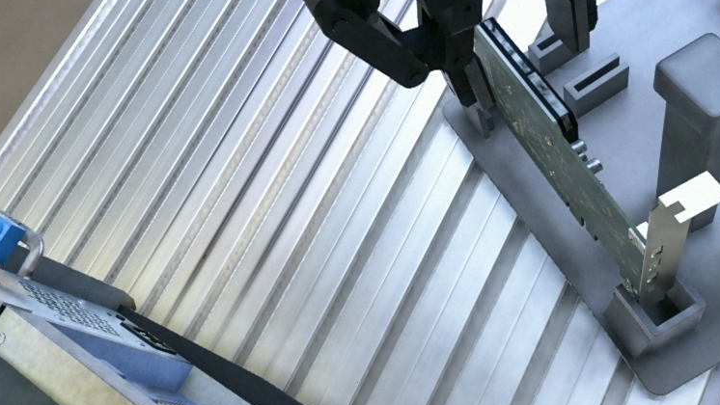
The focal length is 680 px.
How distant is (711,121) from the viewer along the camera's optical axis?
0.251 m

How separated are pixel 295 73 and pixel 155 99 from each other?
116 millimetres

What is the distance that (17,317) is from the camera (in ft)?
0.893

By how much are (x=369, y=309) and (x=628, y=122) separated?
18.6cm

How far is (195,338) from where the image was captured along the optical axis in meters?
0.438

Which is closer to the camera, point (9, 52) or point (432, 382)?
point (432, 382)

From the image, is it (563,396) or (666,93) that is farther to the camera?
(563,396)

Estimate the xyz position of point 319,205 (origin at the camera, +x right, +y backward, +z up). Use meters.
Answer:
(-0.026, -0.448, -0.002)

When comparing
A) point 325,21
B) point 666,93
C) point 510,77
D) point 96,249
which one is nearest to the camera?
point 325,21

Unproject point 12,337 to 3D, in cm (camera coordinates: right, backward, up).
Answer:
(-13.7, -27.0, -5.3)

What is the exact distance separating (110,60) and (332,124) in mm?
221

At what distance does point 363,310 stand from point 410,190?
0.081 metres

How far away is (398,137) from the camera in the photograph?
17.60 inches

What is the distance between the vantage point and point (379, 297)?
411mm

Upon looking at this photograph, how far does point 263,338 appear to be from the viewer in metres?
0.424

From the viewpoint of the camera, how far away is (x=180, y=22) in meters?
0.553

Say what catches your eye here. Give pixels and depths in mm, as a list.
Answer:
- expansion card (559, 148): 315 mm

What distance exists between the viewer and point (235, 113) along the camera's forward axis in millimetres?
494
